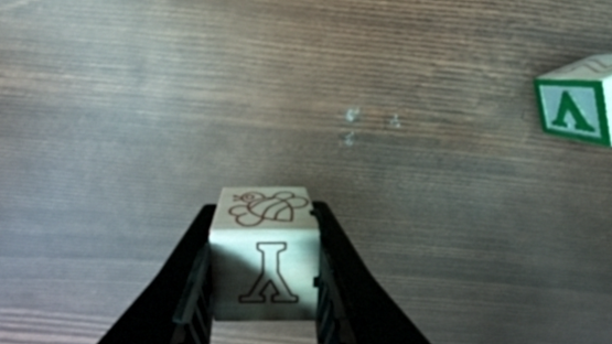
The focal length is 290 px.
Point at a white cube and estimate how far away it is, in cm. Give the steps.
Pixel: (268, 268)
Edge pixels: (209, 254), (319, 254)
Size in the image = 319 - 209 = 110 px
Actual size ≈ 2.9 cm
Depth = focal length × actual size / size in the image = 290 × 2.9 / 110 = 7.6 cm
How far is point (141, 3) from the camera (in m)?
0.130
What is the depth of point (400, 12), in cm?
13.3
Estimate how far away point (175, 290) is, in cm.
6.1
